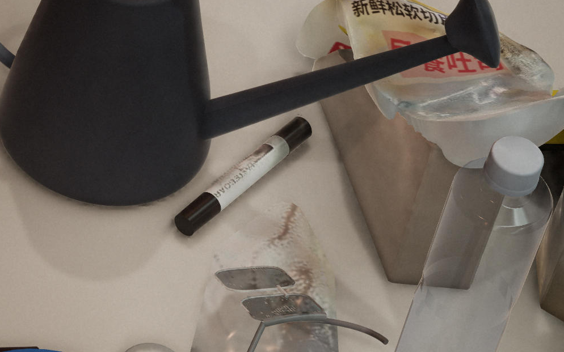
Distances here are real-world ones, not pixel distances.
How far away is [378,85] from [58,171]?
0.734 ft

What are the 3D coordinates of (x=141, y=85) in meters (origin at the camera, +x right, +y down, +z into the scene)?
(-0.092, -0.059, 1.463)

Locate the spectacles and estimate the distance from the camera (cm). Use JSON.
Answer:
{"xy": [268, 309], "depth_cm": 140.9}

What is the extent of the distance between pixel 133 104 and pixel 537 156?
0.980 feet

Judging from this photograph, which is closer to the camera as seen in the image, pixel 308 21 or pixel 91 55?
pixel 91 55

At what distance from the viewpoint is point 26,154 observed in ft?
4.99

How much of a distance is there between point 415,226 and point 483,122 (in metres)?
0.12

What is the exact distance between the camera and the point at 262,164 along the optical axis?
5.117ft

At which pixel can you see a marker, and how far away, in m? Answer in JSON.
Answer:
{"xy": [213, 199], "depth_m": 1.528}

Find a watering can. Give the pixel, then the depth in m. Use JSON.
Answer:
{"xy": [128, 88], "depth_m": 1.462}

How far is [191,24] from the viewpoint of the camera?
4.807 ft

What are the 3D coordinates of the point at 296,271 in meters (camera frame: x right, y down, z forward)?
(0.010, 0.065, 1.515)

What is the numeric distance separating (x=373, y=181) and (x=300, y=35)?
0.485ft

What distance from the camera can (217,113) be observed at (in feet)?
4.99

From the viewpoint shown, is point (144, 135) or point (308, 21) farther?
point (308, 21)

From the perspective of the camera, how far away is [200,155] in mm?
1546

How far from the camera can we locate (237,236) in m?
1.53

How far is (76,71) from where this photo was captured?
4.791 feet

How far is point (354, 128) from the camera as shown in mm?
1564
